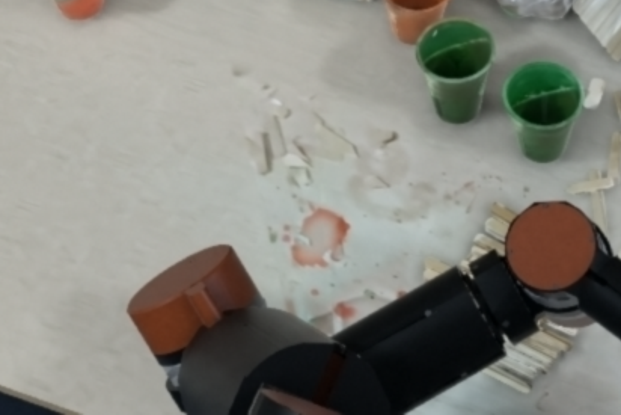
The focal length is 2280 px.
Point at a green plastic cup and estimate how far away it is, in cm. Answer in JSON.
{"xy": [543, 97], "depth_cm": 205.1}
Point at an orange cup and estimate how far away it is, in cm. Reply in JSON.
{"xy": [412, 9], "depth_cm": 204.9}
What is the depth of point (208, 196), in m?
2.033
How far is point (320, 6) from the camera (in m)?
2.152
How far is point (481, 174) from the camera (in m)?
2.050
